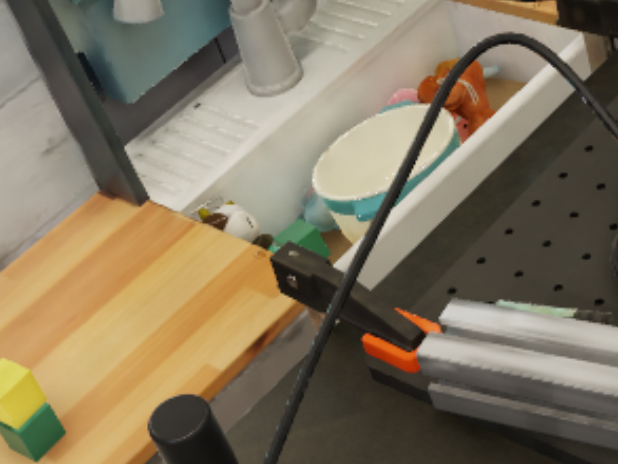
Question: How far does the spot at pixel x=420, y=281 lie from the point of view of this shot? Answer in cm. Round it.
Answer: Approx. 82 centimeters.

Question: Now find how far the green block located at x=30, y=446 is from the yellow block located at x=22, y=395. Answer in cm. Round it.
Answer: Approx. 4 centimeters.

Question: what is distance between the spot at pixel x=60, y=58 and the spot at pixel x=420, y=281
Answer in cm. Round it.
Answer: Approx. 41 centimeters.

Question: Tell me how far into the scene the yellow block located at x=22, y=395 sits, measured from the camera. Answer in cm. Round it.
Answer: Approx. 98 centimeters.

Question: How much distance lies between the spot at pixel x=24, y=433 and the spot at pixel x=136, y=368, point to point? Answer in cm. Round it.
Answer: Approx. 10 centimeters.

